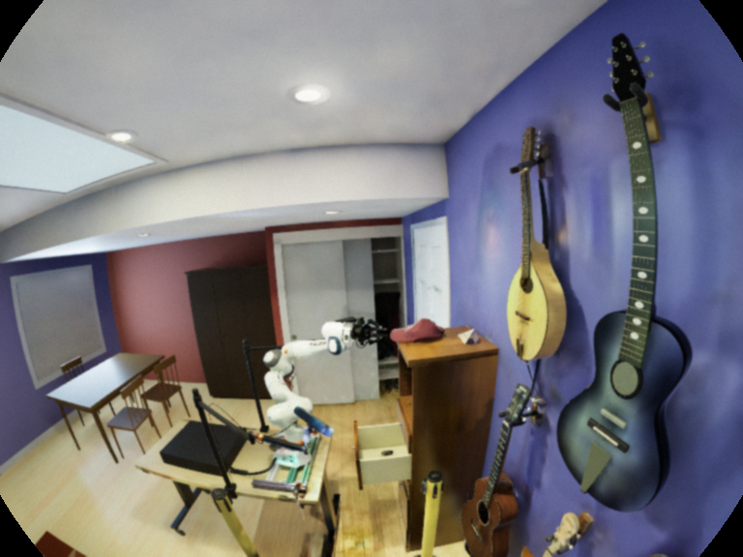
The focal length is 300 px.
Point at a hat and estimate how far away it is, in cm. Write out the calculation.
Pixel: (430, 330)
Edge pixels: (390, 336), (440, 326)
Span in the image = √((440 - 390)² + (336 - 326)²) = 51 px
Actual span ≈ 24.8 cm
Distance from the camera = focal length × actual span / span in the image = 300 × 24.8 / 51 = 145.9 cm
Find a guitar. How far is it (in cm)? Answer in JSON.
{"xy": [480, 522], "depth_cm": 89.2}
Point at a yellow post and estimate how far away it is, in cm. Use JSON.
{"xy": [434, 493], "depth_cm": 96.1}
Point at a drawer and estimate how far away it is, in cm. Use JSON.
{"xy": [393, 438], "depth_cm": 155.3}
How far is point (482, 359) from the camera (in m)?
1.181
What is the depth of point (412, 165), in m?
1.653
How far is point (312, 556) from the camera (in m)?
1.315
